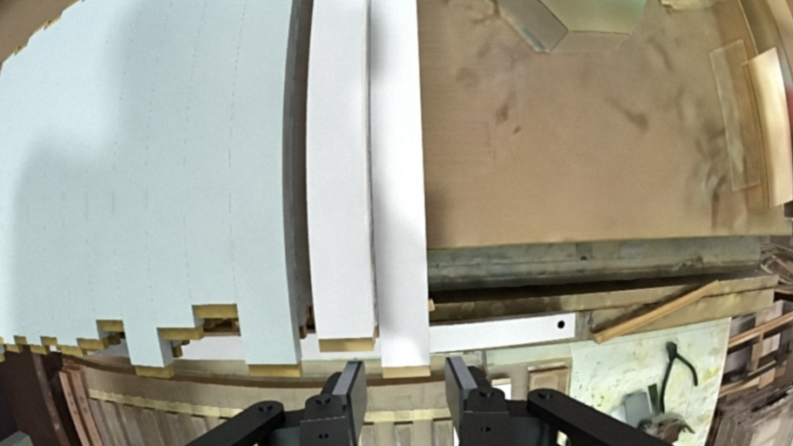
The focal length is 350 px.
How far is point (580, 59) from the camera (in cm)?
19.1
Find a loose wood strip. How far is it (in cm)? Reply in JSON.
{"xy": [658, 311], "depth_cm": 31.9}
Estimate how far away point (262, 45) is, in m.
0.121
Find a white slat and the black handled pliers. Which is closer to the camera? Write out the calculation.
White slat: at (396, 141), depth ≈ 14.7 cm
Black handled pliers: at (672, 345), depth ≈ 42.3 cm
Compare the depths: 14.7 < 42.3
Closer to the camera: white slat
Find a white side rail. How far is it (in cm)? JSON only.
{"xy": [503, 336], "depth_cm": 29.5}
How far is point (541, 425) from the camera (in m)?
0.099
